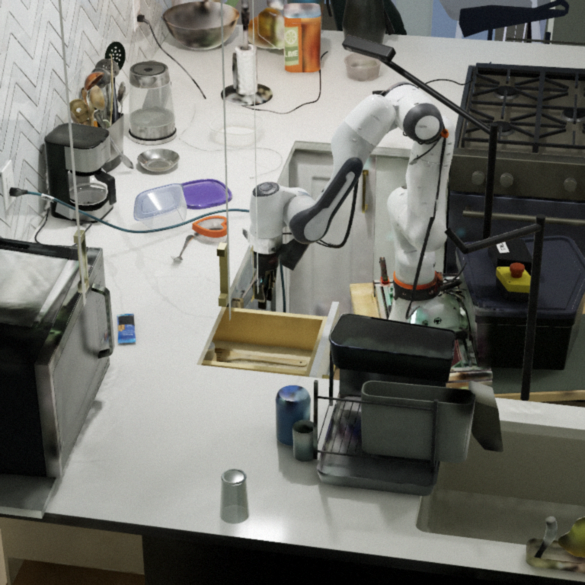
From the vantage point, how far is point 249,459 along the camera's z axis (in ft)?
12.26

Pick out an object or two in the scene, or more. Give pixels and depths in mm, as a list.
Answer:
- wooden spoon [97,103]: 4753 mm
- glass kettle [144,75]: 5056 mm
- emergency stop box [518,282]: 4304 mm
- grey container [454,436]: 3620 mm
- clear lunch box [155,212]: 4623 mm

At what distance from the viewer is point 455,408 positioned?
357.8 cm

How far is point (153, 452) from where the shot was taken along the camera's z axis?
3761 mm

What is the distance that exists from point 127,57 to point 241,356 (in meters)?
1.49

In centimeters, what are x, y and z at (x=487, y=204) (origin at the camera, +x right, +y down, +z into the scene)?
(57.6, -26.0, 472.0)

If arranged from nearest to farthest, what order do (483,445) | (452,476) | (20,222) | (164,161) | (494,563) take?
(494,563)
(483,445)
(452,476)
(20,222)
(164,161)

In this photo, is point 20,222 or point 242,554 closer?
point 242,554

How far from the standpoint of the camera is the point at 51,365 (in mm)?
3507

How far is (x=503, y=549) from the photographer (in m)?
3.46

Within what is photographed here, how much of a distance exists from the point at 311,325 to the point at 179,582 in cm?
103.7

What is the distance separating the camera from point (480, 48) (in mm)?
5846

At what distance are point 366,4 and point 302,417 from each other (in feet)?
7.99

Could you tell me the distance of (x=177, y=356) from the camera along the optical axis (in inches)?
161.91

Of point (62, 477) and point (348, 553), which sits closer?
point (348, 553)

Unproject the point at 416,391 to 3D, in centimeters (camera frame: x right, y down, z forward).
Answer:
(28.3, 22.7, 364.7)

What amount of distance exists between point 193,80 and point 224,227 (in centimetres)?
104.4

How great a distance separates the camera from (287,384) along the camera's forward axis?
400.2 cm
